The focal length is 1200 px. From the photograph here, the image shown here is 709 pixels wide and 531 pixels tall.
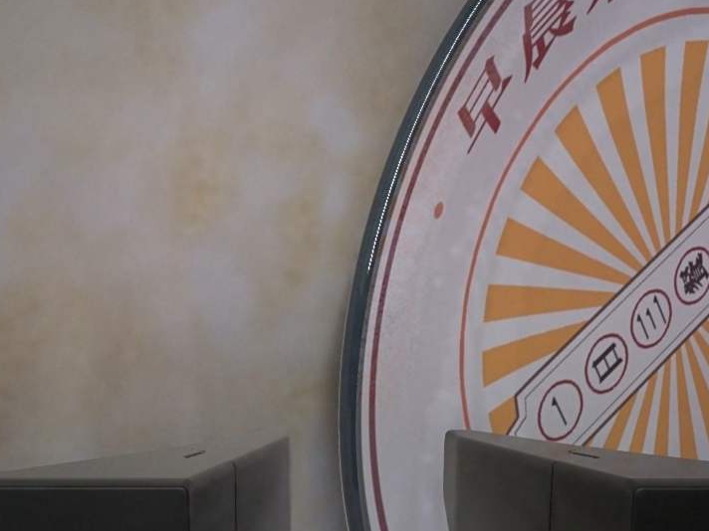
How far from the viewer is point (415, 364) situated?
213mm

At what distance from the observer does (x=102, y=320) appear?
0.630ft

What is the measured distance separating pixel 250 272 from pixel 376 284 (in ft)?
0.089

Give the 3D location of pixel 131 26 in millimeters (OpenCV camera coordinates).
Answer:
(-35, -37, 184)

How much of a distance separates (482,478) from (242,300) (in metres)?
0.072

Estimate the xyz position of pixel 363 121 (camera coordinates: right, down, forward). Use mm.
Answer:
(2, -26, 214)

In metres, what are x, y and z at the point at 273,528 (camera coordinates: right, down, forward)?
(-0.010, 0.032, 0.145)

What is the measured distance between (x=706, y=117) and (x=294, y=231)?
0.329ft

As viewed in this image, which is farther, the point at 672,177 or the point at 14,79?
the point at 672,177

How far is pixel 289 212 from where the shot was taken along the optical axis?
20.9 centimetres

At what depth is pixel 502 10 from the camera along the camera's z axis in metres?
0.196

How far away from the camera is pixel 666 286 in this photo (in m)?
0.260

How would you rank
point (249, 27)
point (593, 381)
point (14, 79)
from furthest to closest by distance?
point (593, 381)
point (249, 27)
point (14, 79)

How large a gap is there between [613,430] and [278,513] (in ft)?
0.422

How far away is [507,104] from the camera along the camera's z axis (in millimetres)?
215

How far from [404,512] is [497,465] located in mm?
76

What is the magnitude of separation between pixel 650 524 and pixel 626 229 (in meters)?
0.154

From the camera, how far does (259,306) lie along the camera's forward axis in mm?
209

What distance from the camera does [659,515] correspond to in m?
0.101

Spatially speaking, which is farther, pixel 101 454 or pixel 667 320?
pixel 667 320

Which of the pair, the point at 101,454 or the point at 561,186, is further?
the point at 561,186

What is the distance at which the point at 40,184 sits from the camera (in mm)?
181

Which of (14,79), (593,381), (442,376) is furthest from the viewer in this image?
(593,381)
